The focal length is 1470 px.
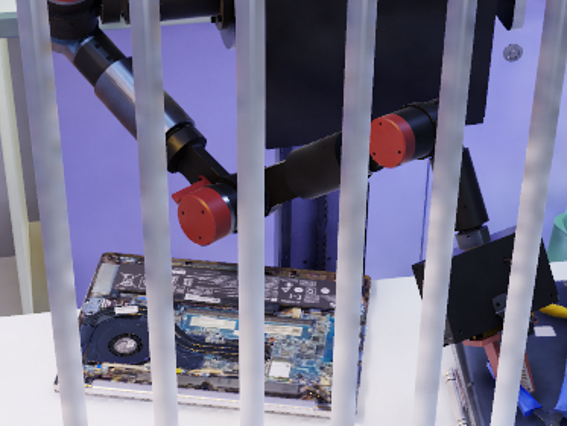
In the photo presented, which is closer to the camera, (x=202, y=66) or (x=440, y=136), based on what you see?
(x=440, y=136)

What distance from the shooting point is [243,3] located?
1.019 m

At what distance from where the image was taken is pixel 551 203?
3.113m

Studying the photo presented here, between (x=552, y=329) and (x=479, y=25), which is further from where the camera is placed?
(x=479, y=25)

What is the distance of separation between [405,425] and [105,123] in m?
1.359

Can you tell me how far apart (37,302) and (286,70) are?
148.6 centimetres

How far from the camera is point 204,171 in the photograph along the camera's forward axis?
171.2 cm

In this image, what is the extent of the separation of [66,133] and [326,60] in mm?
1103

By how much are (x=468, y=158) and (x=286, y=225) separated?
75.0 cm

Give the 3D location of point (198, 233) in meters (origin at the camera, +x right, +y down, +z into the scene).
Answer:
(-0.097, 0.023, 1.674)

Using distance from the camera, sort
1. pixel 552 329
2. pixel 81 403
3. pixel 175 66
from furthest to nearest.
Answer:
pixel 175 66, pixel 552 329, pixel 81 403

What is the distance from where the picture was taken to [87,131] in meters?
2.807

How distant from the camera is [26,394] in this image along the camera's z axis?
1.625 meters

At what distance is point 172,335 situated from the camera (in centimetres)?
119.4

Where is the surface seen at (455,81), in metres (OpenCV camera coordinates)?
(0.127, -0.097, 1.084)

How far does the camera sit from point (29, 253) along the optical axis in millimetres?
3260

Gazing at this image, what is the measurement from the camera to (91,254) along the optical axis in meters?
2.986
